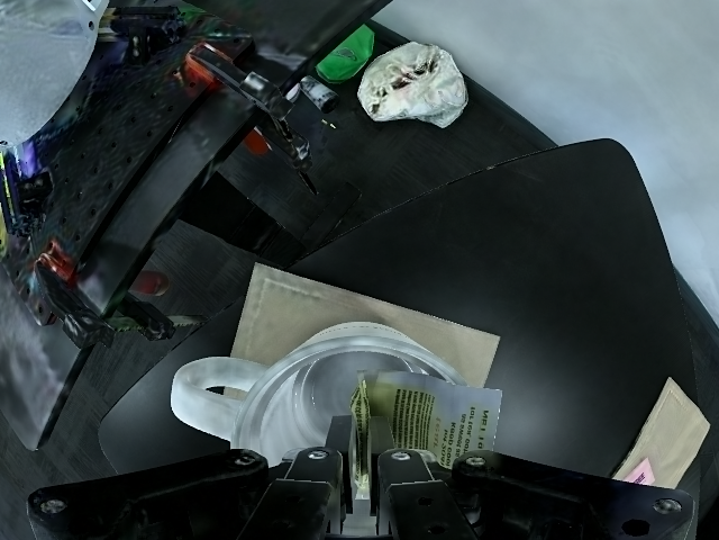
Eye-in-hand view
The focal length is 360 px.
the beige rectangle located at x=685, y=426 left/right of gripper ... Right.
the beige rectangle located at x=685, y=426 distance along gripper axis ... 95 mm.
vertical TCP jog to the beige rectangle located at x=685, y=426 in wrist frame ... Down 73 mm.
